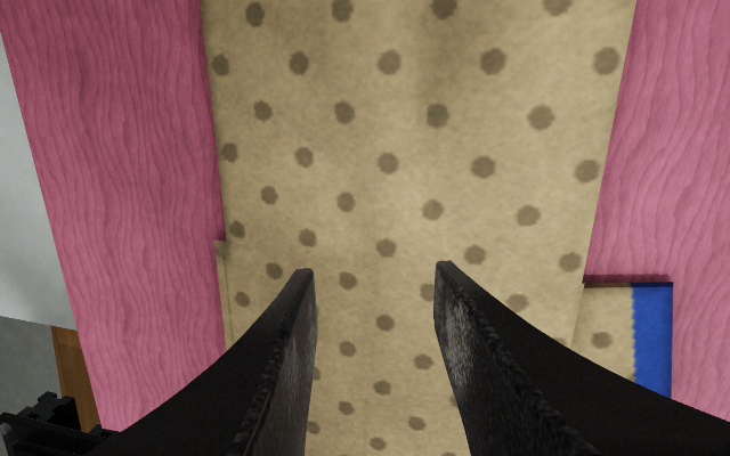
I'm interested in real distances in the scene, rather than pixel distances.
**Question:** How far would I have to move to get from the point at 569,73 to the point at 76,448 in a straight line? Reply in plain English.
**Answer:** About 43.7 cm apart.

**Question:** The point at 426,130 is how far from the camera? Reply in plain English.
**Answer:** About 15.4 cm from the camera.

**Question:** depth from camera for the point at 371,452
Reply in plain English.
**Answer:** It's 21.1 cm away.

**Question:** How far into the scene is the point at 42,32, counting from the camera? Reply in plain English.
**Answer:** Estimated at 18.6 cm.

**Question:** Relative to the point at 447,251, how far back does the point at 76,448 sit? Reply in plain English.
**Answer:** Looks like 17.3 cm.

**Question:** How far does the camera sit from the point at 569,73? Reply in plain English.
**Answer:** The point at 569,73 sits about 13.8 cm away.

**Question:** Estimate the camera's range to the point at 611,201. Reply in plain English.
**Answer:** It's 16.1 cm away.

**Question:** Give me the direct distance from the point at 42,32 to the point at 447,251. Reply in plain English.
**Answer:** ~20.6 cm

